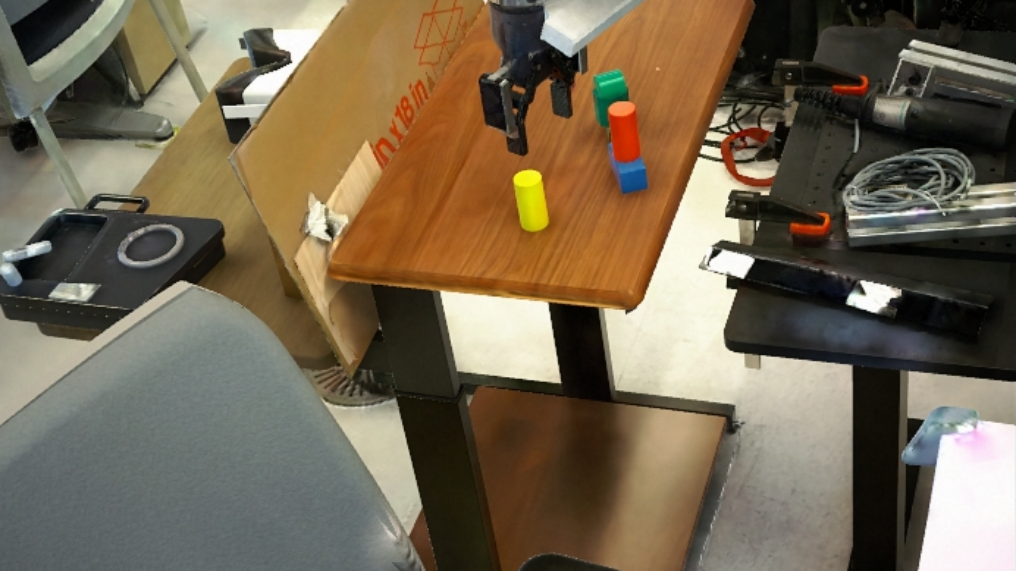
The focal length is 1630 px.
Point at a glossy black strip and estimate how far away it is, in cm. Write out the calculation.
Location: (872, 285)
Endpoints: (706, 252), (983, 316)
Apparent span = sqrt((983 - 706)**2 + (316 - 252)**2) = 284 px
Physical span ~ 28.7 cm
Distance from the camera = focal length * physical span / apparent span = 1630 * 28.7 / 284 = 164.7 cm
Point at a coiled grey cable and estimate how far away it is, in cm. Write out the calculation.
Location: (883, 204)
Endpoints: (845, 189), (974, 173)
Apparent span = sqrt((974 - 845)**2 + (189 - 173)**2) = 130 px
Physical span ~ 12.9 cm
Distance from the camera = focal length * physical span / apparent span = 1630 * 12.9 / 130 = 161.7 cm
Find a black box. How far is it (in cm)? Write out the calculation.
Location: (97, 269)
Endpoints: (1, 310), (185, 217)
Apparent span = sqrt((185 - 1)**2 + (310 - 217)**2) = 206 px
Physical span ~ 24.8 cm
Distance from the camera = focal length * physical span / apparent span = 1630 * 24.8 / 206 = 196.2 cm
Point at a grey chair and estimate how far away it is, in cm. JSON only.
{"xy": [30, 3], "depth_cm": 279.8}
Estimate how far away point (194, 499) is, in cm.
120.4
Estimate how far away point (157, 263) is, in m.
1.957
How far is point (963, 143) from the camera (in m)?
1.777
